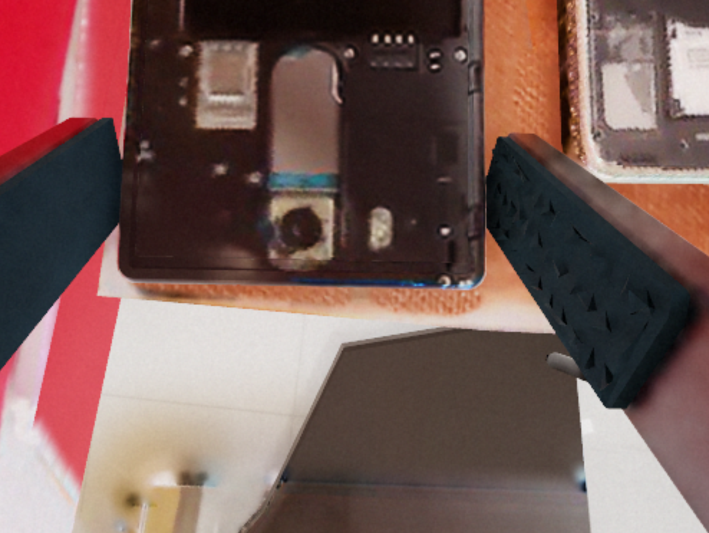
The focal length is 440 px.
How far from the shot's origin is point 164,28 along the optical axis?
0.09 meters

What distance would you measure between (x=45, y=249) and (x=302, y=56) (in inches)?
2.40

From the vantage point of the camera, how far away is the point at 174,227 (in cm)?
8.7

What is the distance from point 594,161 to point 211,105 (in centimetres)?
9.6

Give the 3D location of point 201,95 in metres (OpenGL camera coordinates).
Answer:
(-0.032, 0.036, -0.088)

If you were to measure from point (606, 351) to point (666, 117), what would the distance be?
9.4 centimetres

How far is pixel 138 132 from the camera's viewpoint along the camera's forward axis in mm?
88

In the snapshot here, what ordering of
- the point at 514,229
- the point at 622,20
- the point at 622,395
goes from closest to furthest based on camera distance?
the point at 622,395
the point at 514,229
the point at 622,20

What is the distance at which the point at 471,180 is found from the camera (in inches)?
3.68

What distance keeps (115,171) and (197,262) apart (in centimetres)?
2.5

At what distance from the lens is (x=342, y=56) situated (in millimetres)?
91

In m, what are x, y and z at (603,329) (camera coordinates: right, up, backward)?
(0.031, -0.008, -0.058)

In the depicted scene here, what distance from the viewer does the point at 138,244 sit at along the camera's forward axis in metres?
0.09

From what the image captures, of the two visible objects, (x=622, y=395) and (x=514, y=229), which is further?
(x=514, y=229)

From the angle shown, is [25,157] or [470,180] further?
[470,180]

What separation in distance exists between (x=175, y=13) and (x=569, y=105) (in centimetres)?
10.0

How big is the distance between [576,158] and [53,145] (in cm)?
12.0

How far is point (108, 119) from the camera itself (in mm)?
81

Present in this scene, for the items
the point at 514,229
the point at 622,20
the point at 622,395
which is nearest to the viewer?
the point at 622,395

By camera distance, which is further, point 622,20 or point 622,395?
point 622,20

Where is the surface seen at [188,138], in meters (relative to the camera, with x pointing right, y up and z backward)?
(-0.034, 0.027, -0.088)

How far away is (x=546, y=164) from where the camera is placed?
77mm

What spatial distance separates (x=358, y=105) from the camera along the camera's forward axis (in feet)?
0.30
